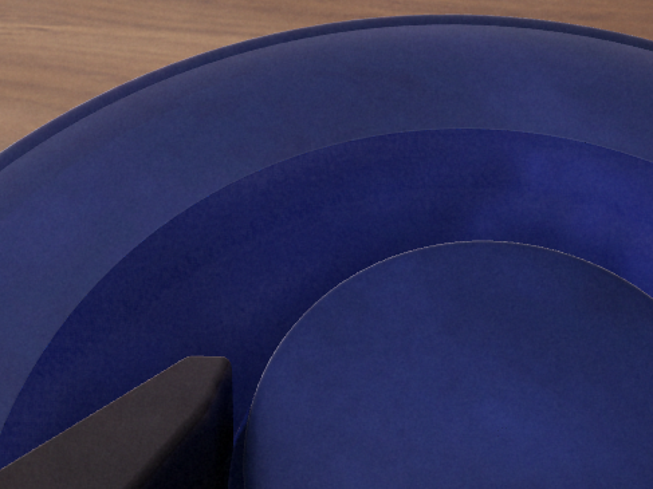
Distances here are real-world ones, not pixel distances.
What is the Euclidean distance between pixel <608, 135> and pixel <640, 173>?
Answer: 0.7 cm
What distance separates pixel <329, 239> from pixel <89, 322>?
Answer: 2.8 cm
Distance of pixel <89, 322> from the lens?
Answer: 12.4 cm
